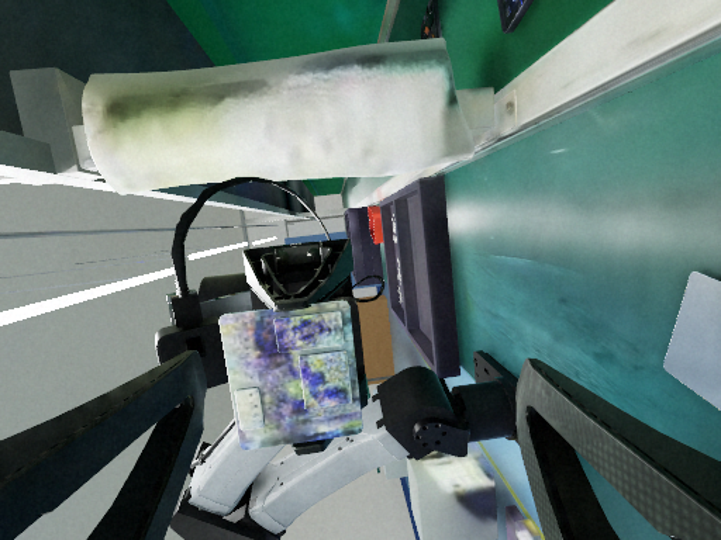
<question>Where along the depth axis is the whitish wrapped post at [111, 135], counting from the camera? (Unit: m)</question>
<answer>0.335</answer>
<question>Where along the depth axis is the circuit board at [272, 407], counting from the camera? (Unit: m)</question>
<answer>0.165</answer>
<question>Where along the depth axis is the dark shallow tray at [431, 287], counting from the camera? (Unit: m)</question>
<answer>0.620</answer>
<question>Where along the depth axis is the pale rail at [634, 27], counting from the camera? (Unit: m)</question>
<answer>0.209</answer>
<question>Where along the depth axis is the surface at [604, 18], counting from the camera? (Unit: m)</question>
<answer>0.229</answer>
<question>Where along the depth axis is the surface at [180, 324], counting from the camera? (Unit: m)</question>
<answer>0.232</answer>
